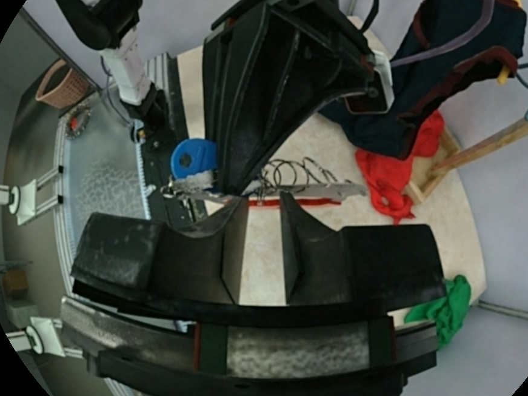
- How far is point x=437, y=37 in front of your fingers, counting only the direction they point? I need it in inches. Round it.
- That'd be 10 inches.
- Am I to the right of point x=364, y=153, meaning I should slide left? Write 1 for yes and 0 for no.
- 0
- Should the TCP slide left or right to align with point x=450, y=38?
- Right.
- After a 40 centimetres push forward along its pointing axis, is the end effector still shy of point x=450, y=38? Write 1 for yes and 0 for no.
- 0
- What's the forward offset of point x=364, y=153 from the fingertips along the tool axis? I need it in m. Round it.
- Point x=364, y=153: 0.25 metres.
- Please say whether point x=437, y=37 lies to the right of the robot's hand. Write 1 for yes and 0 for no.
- 1
